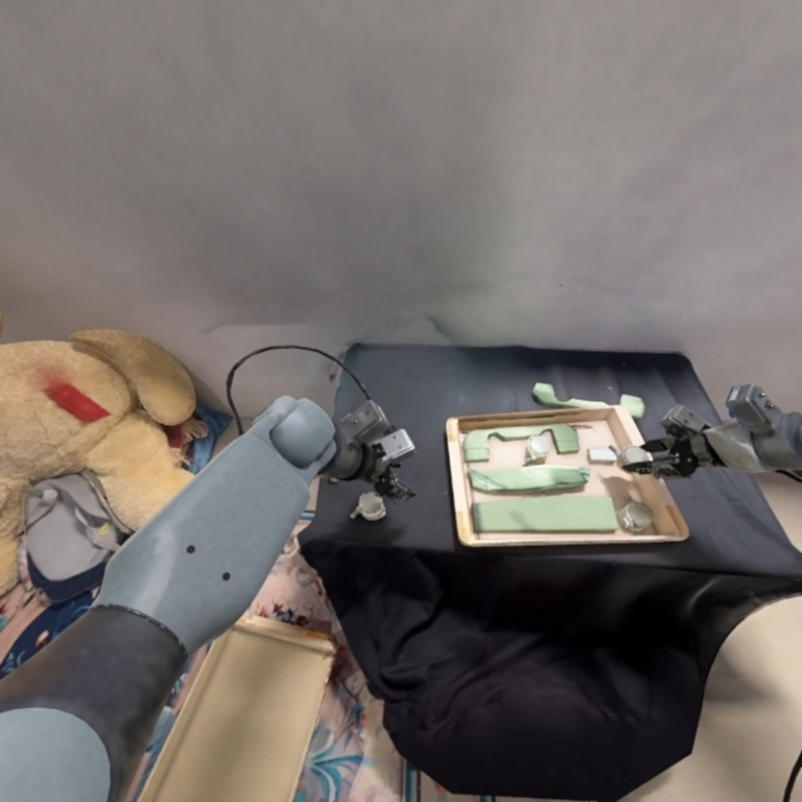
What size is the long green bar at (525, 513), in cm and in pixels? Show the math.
True size: about 27.5 cm
Opposite edges: (472, 514), (614, 513)
Apparent size = sqrt((614 - 472)^2 + (514 - 513)^2) = 142 px
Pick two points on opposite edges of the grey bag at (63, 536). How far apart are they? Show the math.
True size: about 31.1 cm
Opposite edges: (27, 491), (99, 581)
Apparent size = sqrt((99 - 27)^2 + (581 - 491)^2) = 115 px
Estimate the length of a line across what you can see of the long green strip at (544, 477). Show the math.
True size: about 23.4 cm
Opposite edges: (470, 481), (588, 476)
Apparent size = sqrt((588 - 470)^2 + (481 - 476)^2) = 118 px
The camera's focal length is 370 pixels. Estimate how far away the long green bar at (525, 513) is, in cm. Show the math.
Distance from the camera = focal length * true size / apparent size = 370 * 27.5 / 142 = 71.7 cm
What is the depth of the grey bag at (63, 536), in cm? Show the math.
Distance from the camera = focal length * true size / apparent size = 370 * 31.1 / 115 = 100.1 cm
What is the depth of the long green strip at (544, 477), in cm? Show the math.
Distance from the camera = focal length * true size / apparent size = 370 * 23.4 / 118 = 73.4 cm
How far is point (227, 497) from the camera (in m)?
0.298
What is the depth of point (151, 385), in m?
1.058
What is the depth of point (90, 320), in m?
1.065
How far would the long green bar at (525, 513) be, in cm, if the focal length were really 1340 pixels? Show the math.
Distance from the camera = focal length * true size / apparent size = 1340 * 27.5 / 142 = 259.5 cm
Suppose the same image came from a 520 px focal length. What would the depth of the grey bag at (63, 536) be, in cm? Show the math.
Distance from the camera = focal length * true size / apparent size = 520 * 31.1 / 115 = 140.6 cm
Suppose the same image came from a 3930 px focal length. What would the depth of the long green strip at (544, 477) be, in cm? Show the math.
Distance from the camera = focal length * true size / apparent size = 3930 * 23.4 / 118 = 779.3 cm
